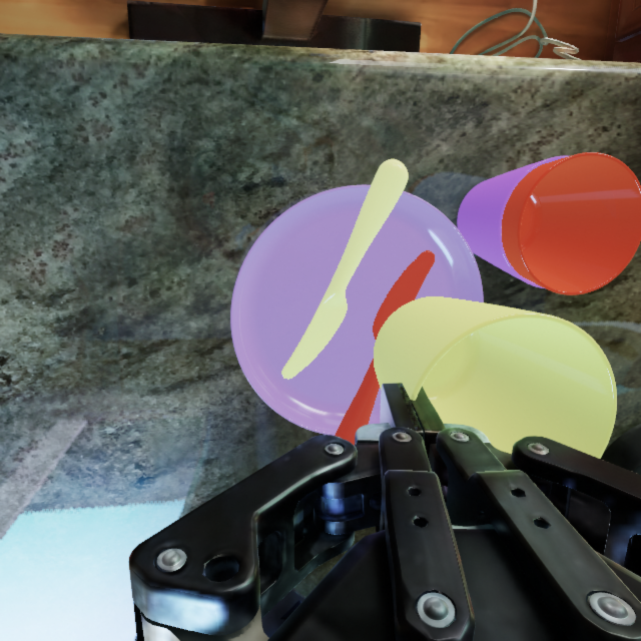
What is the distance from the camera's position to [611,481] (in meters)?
0.106

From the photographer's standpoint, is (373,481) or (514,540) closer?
(514,540)

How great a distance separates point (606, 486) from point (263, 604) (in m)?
0.079

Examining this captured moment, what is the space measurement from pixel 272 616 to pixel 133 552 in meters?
0.380

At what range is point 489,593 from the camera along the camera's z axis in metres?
0.079

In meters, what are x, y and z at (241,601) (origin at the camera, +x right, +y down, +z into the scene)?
(-0.013, 0.046, 0.077)

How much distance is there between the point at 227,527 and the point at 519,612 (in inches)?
2.05

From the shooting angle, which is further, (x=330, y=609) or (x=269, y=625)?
(x=269, y=625)

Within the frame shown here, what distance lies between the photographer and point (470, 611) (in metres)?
0.068

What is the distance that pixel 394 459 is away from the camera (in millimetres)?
114

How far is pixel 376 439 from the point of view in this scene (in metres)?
0.134

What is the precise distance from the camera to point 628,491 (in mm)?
103

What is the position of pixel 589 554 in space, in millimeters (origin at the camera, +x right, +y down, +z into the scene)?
(45, 39, 79)

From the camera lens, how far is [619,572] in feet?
0.276

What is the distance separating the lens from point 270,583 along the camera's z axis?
103mm

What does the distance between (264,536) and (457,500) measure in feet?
0.150

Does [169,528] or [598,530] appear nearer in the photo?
[169,528]

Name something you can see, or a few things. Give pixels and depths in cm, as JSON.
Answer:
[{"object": "yellow green utensil", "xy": [366, 224], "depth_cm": 31.7}, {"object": "purple cup", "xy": [482, 237], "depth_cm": 30.1}, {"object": "red orange cup", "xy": [551, 241], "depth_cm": 32.6}]
